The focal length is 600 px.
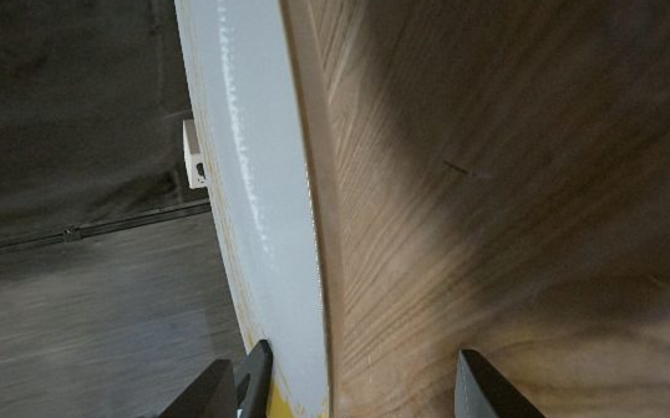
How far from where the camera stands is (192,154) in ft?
3.351

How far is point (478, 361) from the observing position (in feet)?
0.333

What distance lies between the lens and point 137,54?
844 mm

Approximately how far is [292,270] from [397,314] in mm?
167

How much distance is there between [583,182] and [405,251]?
157 millimetres

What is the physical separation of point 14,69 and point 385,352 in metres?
0.658

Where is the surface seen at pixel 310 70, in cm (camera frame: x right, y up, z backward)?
(-0.4, 2.5, -10.9)

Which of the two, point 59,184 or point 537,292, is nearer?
point 537,292

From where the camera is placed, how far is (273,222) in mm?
236

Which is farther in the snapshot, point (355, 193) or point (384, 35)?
point (355, 193)

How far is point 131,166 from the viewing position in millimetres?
1127

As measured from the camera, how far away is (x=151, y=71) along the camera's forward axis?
2.932ft

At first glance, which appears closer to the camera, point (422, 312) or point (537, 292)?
point (537, 292)

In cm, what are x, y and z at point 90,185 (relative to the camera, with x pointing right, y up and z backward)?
(-46.9, 4.4, -115.6)

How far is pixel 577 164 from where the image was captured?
193 mm

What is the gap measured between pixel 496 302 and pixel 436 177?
0.065 m

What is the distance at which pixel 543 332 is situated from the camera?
229 mm

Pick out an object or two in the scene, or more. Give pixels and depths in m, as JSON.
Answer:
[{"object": "white plate", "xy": [226, 61], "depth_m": 0.272}]
